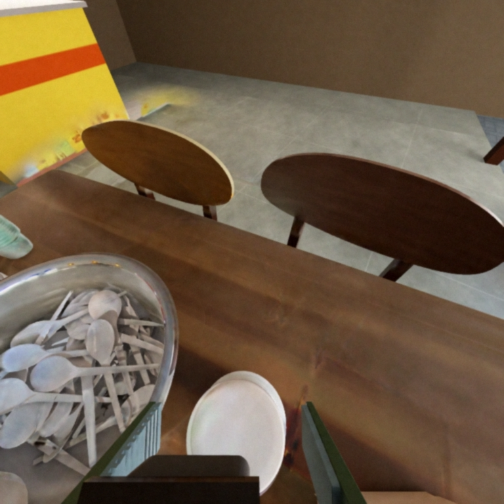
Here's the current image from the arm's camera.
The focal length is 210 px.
**Question:** The white plastic spoon at (8, 396), relative to the gripper: left side or right side?
(A) left
(B) right
**Answer:** A

**Question:** I need to point straight at the surface at (430, 474). How much left/right, how much up/down?
(A) left by 0.237 metres, up by 0.165 metres
(B) right by 0.237 metres, down by 0.165 metres
(C) left by 0.237 metres, down by 0.165 metres
(D) right by 0.237 metres, up by 0.165 metres
**Answer:** B

**Question:** What planar nudge makes the fingers point straight at the surface at (448, 483)?
(A) right by 0.254 metres, down by 0.172 metres
(B) left by 0.254 metres, down by 0.172 metres
(C) left by 0.254 metres, up by 0.172 metres
(D) right by 0.254 metres, up by 0.172 metres
**Answer:** A

**Question:** Up or down from the gripper's aim in the wrist cam: how far to the surface at (424, 475)?
(A) down by 0.166 metres
(B) up by 0.166 metres
**Answer:** A

**Question:** Should the jaws be shifted right to match up with the surface at (424, 475)?
(A) No
(B) Yes
**Answer:** B

